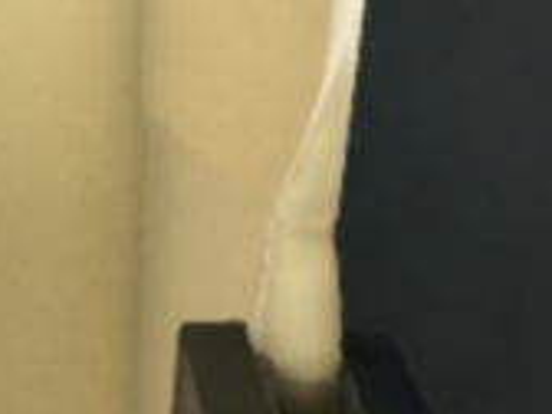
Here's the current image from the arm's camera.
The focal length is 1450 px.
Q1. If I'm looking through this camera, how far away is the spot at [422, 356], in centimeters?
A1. Around 34 cm

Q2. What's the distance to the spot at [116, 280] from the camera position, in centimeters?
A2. Around 32 cm

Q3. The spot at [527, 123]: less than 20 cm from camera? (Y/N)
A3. N

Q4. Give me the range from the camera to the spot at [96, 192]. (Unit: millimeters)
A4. Around 312 mm

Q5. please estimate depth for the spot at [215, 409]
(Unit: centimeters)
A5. Around 14 cm

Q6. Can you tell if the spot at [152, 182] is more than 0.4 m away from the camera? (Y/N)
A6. N

